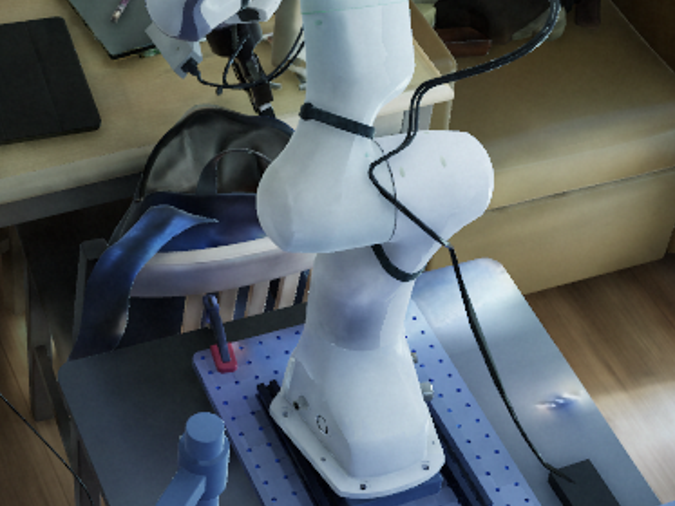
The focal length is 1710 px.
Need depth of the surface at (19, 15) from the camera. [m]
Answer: It's roughly 2.58m from the lens.
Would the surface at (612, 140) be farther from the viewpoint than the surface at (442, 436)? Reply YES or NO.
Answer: YES
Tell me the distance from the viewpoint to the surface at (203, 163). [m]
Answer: I'd estimate 2.36m.
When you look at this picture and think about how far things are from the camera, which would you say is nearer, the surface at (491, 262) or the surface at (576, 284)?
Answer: The surface at (491, 262) is closest.
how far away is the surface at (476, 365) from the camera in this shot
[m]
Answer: 2.17m, roughly.
